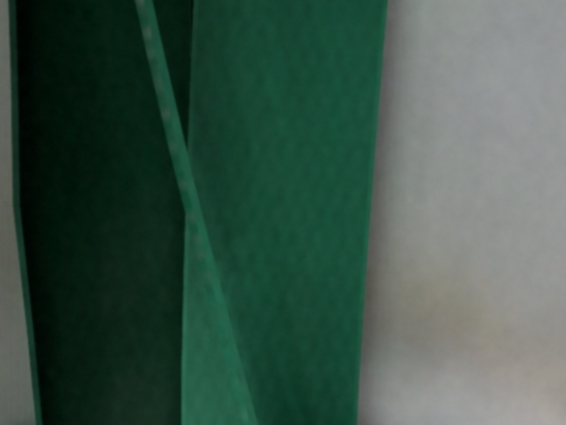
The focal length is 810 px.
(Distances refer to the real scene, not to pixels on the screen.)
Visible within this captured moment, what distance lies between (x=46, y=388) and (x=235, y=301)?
0.020m

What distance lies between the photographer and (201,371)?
7.4cm

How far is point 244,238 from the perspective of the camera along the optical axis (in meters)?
0.072

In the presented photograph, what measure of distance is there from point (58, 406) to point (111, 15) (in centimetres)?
3.6

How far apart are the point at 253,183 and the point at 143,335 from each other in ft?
0.058

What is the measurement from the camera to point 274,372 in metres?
0.074

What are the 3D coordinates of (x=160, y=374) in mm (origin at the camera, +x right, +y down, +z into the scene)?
(-11, 15, 76)

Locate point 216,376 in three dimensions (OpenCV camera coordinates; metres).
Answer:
(-0.006, 0.015, 0.074)

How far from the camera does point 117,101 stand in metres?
0.070

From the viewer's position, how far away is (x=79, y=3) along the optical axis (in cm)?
6.8

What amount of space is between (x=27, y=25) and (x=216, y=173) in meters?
0.020

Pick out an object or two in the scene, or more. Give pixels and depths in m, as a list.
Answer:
- green strip (225, 333): 0.053 m

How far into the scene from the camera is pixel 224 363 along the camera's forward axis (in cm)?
7.4

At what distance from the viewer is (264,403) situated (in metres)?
0.075

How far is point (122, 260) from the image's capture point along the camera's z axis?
0.239 ft
